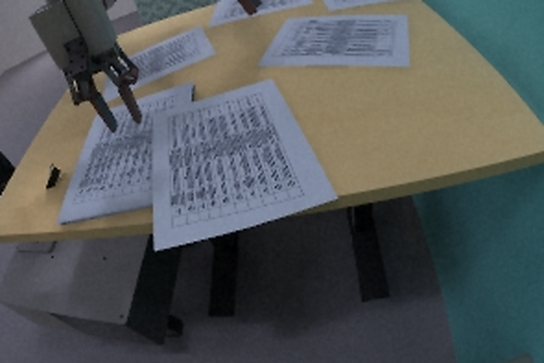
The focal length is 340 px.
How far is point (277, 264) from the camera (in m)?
1.125
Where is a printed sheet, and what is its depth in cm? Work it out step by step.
Position in the image: (246, 155)
Edge pixels: (153, 184), (305, 139)
Size in pixels = √((305 - 153)² + (184 - 139)²) = 159 px
True size ≈ 21.4 cm
Distance = focal length × true size / size in pixels = 340 × 21.4 / 159 = 45.8 cm
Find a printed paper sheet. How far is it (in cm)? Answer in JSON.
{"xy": [98, 181], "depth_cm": 50.4}
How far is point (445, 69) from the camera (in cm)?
46.3
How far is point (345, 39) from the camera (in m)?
0.605
